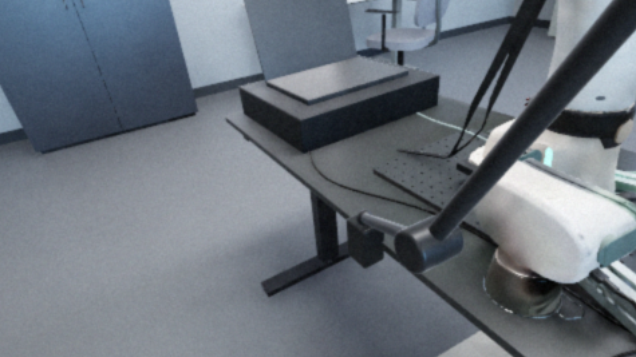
Question: Can you tell me whether the dark grey cylinder at 512,277 or the laptop at 295,40 is closer to the camera? Answer in JSON.
Answer: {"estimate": "dark grey cylinder"}

Question: Can you tell me whether the point at 280,206 or the black box at 261,103 is closer to the camera? Answer in JSON.
Answer: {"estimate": "black box at 261,103"}

Question: Can you tell me whether the point at 208,322 or the point at 177,270 is closer to the camera? Answer in JSON.
Answer: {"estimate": "point at 208,322"}

Question: Can you tell me whether the point at 177,334 or the point at 304,231 is closer to the camera? Answer in JSON.
Answer: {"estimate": "point at 177,334"}

Question: Can you tell me whether the point at 522,356 or the point at 604,30 is closer to the camera? Answer in JSON.
Answer: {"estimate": "point at 604,30"}

